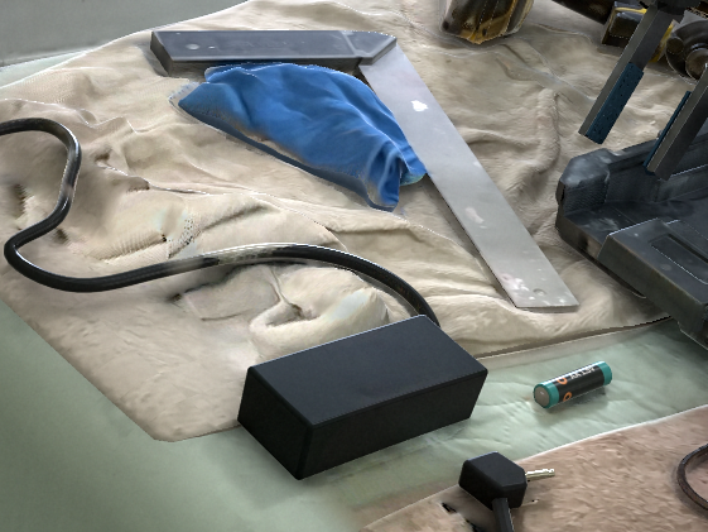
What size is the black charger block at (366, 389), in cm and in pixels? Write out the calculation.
Real size ~ 12.8 cm
Edges: (248, 433), (468, 352)
Apparent size = sqrt((468 - 248)**2 + (433 - 352)**2) = 234 px
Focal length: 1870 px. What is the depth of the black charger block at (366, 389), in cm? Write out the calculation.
Distance = focal length * real size / apparent size = 1870 * 12.8 / 234 = 102.3 cm
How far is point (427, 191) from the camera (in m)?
1.181
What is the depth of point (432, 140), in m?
1.222
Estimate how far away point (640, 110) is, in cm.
130.6
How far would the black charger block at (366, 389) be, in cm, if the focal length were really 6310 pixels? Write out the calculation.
Distance = focal length * real size / apparent size = 6310 * 12.8 / 234 = 345.2 cm
